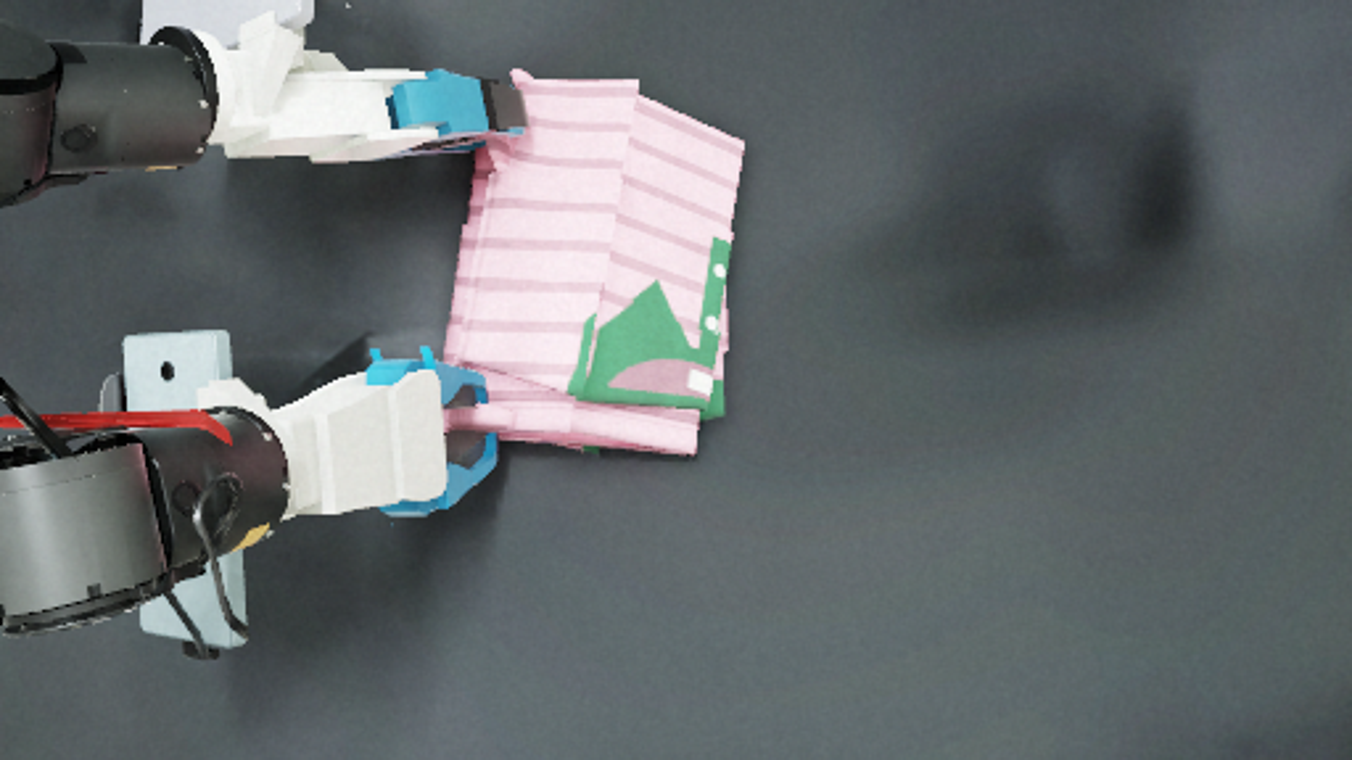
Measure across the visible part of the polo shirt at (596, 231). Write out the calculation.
Actual size ≈ 23.4 cm
Endpoints: (577, 448), (610, 81)
Size in pixels = sqrt((610 - 577)^2 + (448 - 81)^2) = 368 px
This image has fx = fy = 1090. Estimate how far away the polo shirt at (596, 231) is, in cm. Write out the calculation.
Distance from the camera = focal length * actual size / size in pixels = 1090 * 23.4 / 368 = 69.3 cm
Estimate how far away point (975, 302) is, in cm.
70.7
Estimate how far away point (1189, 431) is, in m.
0.685
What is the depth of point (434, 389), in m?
0.573
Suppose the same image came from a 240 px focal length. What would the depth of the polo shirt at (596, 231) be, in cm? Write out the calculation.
Distance from the camera = focal length * actual size / size in pixels = 240 * 23.4 / 368 = 15.3 cm
